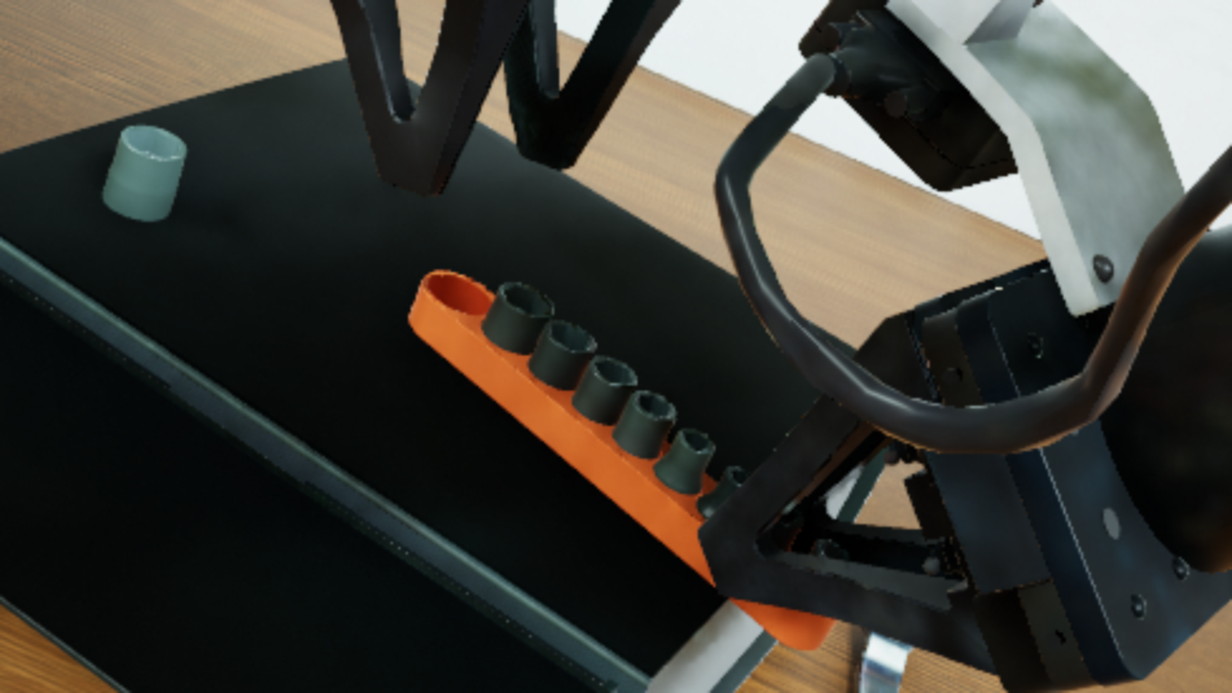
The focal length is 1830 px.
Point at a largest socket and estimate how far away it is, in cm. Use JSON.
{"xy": [152, 175], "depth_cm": 42.6}
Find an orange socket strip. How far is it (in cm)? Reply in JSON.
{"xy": [449, 306], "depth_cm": 43.0}
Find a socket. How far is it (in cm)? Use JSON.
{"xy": [512, 321], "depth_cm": 40.3}
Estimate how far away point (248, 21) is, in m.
0.756
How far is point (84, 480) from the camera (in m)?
0.406
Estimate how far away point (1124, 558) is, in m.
0.294
